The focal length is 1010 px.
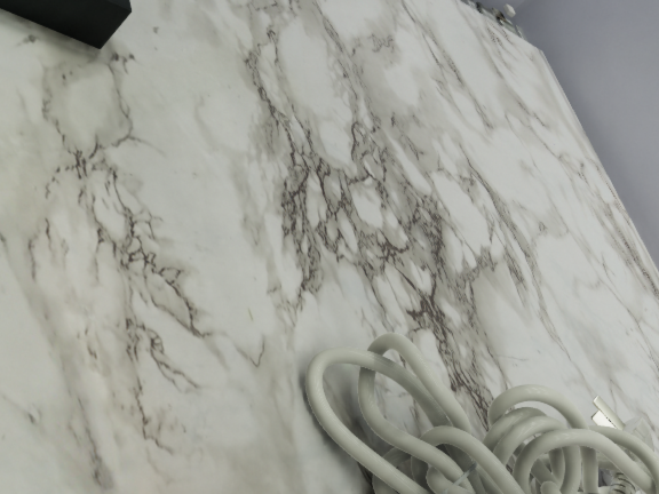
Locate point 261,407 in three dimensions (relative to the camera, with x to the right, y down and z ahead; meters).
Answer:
(-0.026, 0.061, 0.381)

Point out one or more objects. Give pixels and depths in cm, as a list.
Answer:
- tangled white cable (457, 461): 39.5 cm

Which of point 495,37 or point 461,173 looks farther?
point 495,37

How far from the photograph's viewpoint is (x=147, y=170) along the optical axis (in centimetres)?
41.6

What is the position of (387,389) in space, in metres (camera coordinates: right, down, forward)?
(0.026, 0.063, 0.445)

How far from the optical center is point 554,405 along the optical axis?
16.32 inches

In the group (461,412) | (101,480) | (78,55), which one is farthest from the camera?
(78,55)

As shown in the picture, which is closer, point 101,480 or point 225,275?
point 101,480

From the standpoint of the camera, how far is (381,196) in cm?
54.4

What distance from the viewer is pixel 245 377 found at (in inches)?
15.14

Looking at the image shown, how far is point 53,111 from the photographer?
39.6 cm

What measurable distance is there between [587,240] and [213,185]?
1.192 feet

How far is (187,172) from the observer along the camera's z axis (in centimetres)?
43.5

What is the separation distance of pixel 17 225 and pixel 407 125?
32.1 cm

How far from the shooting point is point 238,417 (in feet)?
1.212

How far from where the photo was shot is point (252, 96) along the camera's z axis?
0.510 metres

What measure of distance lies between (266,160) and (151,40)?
0.078 meters

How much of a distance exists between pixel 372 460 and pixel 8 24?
0.228 metres
